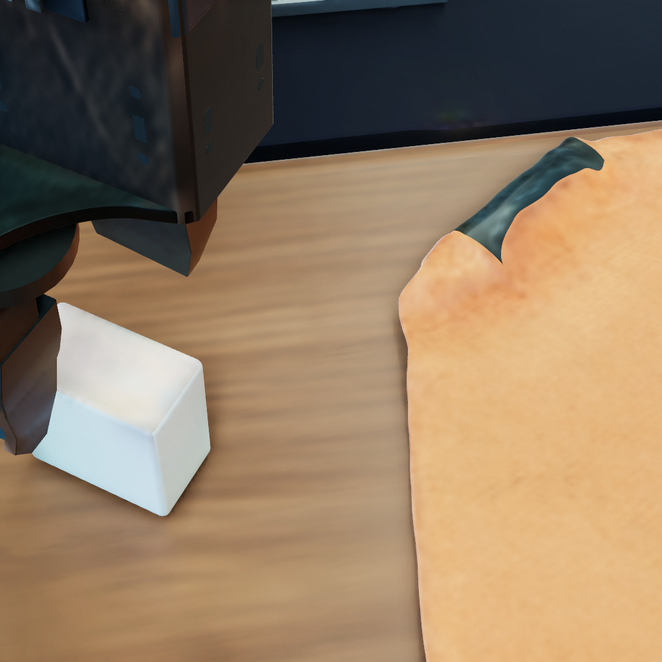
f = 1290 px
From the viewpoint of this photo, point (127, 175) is nineteen centimetres away.
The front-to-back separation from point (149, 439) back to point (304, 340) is six centimetres.
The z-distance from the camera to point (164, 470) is twenty-seven centimetres.
